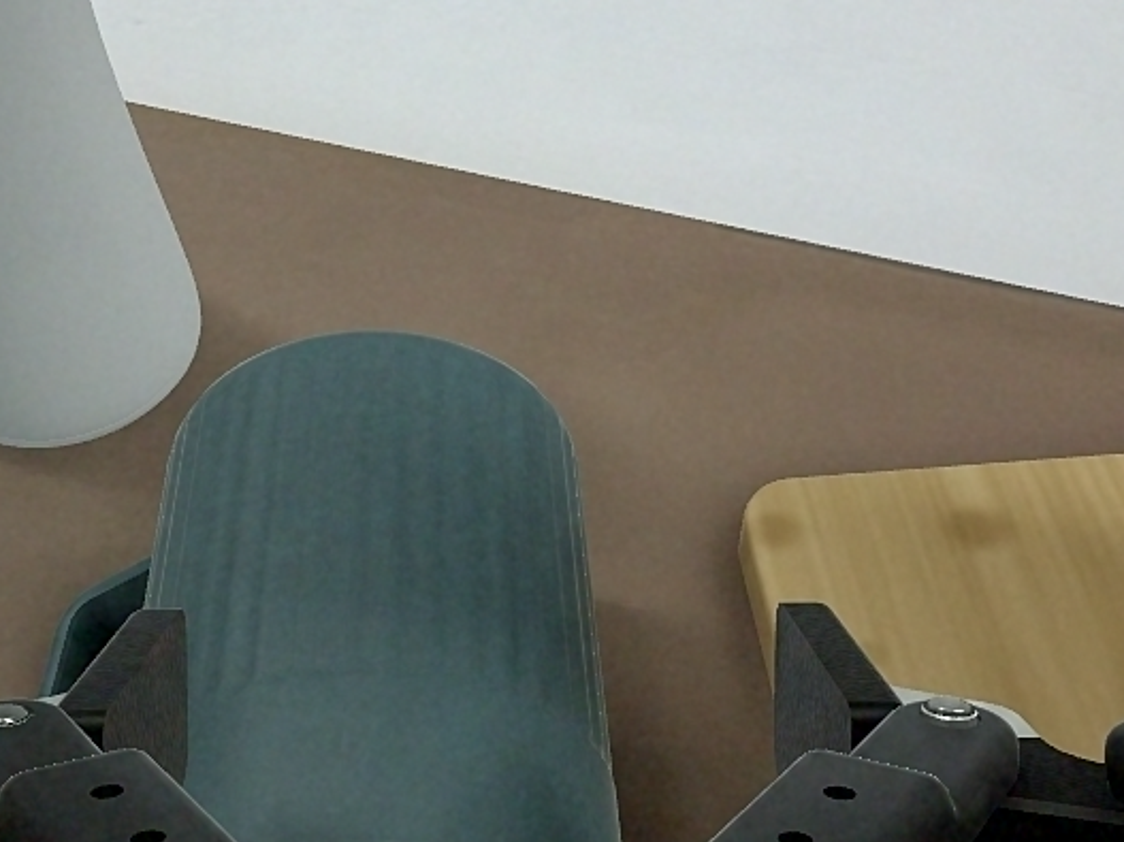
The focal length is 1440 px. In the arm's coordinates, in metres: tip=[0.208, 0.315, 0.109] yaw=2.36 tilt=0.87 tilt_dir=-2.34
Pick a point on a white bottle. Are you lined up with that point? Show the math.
White bottle: pixel (35, 175)
Where the gripper would land if lowered straight down: (485, 754)
Gap right in the picture: about -0.094 m
Gap up in the picture: about 0.127 m
Picture right, in the arm's axes = (cos(yaw), sin(yaw)) = (cos(2.36), sin(2.36)) = (-0.710, 0.704)
Picture up, in the arm's axes = (-sin(yaw), cos(yaw)) = (-0.704, -0.710)
Move = gap right * picture right + gap up * picture up = -0.094 * (-0.710, 0.704) + 0.127 * (-0.704, -0.710) = (-0.023, -0.156) m
New position = tip + move = (0.208, 0.315) + (-0.023, -0.156) = (0.185, 0.159) m
Distance to move = sqrt((-0.023)^2 + (-0.156)^2) = 0.158 m
Lined up (within 0.02 m)? 0.158 >= 0.02, so no
